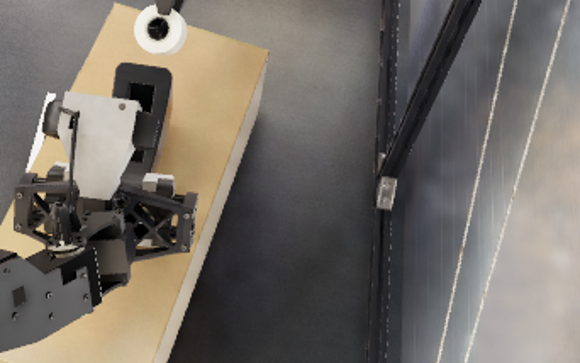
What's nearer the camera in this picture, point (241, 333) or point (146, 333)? Point (146, 333) is closest.
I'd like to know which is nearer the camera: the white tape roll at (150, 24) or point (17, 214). Point (17, 214).
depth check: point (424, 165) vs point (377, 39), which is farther Point (377, 39), it's more distant.
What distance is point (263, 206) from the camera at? 41.9 in, roughly.
